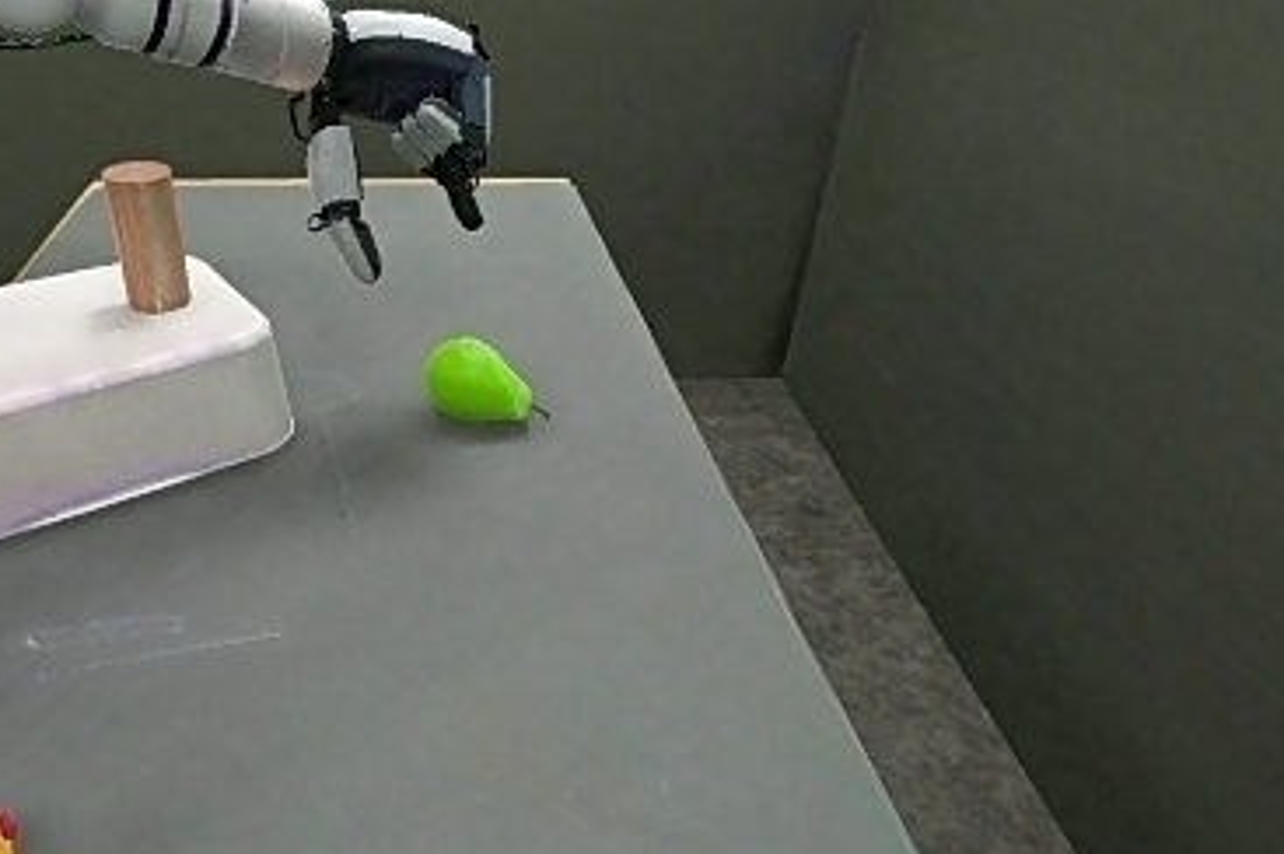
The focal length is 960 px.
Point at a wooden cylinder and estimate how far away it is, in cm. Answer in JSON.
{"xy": [159, 236], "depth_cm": 67.2}
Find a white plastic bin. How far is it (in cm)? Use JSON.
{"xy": [64, 435], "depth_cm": 62.2}
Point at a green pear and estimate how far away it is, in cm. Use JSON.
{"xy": [467, 386], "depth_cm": 73.0}
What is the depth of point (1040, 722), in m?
1.42
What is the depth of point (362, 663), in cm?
54.5
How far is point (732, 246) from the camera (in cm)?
226.3
